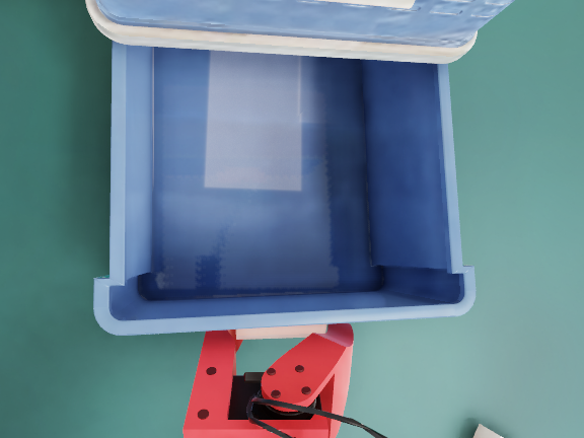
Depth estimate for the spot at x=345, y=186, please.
About 20.5 cm
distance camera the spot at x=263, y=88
About 20.0 cm
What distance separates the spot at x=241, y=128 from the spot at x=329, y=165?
About 4.7 cm
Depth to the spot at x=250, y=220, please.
About 19.2 cm
